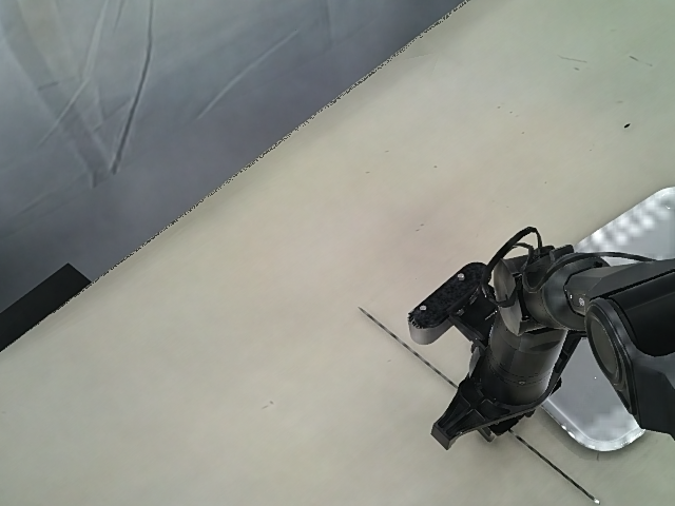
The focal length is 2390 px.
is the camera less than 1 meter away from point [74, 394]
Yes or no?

no

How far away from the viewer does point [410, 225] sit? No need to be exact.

about 2.2 meters

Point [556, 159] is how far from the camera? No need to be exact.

about 2.2 meters

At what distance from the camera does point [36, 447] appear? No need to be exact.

about 2.1 meters

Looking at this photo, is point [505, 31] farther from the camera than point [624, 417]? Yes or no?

yes

